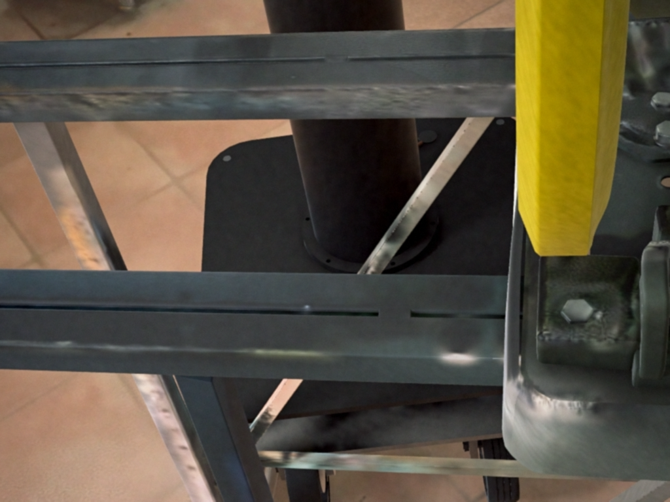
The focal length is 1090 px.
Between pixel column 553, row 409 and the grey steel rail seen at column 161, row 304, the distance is 27.4 cm.
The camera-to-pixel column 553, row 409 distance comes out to 53.8 cm.
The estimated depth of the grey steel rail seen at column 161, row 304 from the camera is 69.5 cm.
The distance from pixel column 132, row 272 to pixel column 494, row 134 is 100.7 cm.
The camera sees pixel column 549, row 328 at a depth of 54.0 cm.
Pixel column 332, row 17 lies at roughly 118.2 cm from the camera.
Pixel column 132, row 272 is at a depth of 71.6 cm.
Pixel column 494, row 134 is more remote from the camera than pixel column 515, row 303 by 104.8 cm.
